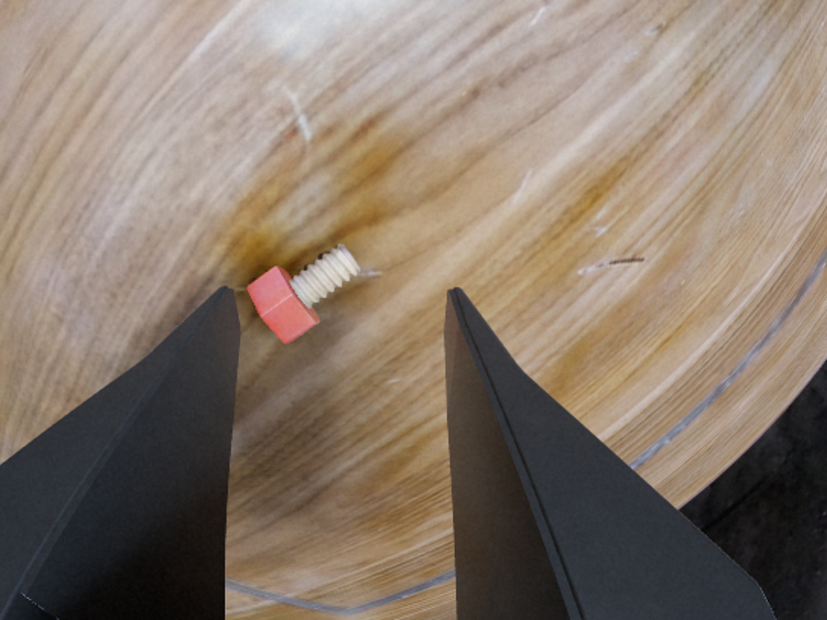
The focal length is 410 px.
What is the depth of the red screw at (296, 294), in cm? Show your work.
Real size ≈ 3.3 cm
Endpoints: (262, 319), (351, 255)
Apparent size = √((351 − 262)² + (319 − 255)²) = 110 px
Depth = focal length × real size / apparent size = 410 × 3.3 / 110 = 12.3 cm
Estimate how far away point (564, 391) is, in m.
0.19
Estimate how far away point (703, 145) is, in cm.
13.7
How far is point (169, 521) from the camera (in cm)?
4.9
